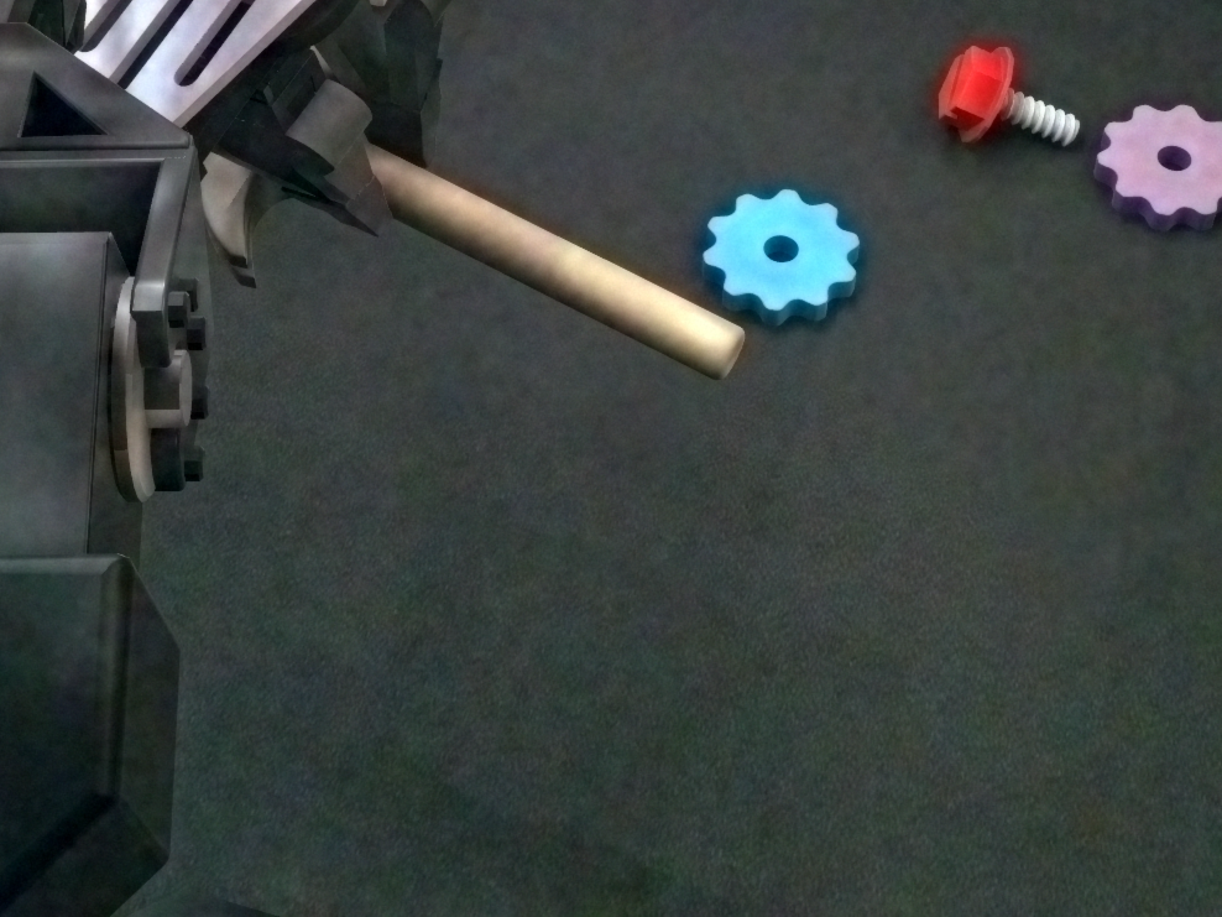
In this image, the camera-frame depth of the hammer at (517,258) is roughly 28 inches.
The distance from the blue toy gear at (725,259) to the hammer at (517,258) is 7 inches.
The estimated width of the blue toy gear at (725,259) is 2 inches.
